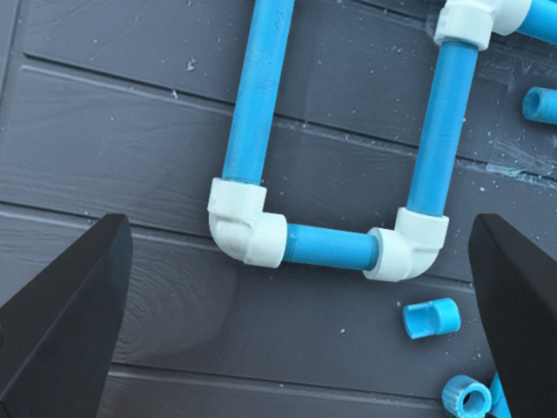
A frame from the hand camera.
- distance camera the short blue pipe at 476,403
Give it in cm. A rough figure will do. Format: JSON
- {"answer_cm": 38}
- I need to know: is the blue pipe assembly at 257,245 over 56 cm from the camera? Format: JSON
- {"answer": false}
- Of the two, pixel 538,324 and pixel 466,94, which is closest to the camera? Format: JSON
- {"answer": "pixel 538,324"}
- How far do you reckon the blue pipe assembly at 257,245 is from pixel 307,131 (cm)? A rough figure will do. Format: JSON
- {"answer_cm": 8}
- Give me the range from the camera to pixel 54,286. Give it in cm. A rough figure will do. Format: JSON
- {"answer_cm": 10}
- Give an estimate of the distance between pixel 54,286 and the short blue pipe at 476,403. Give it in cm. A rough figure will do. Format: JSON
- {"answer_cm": 35}
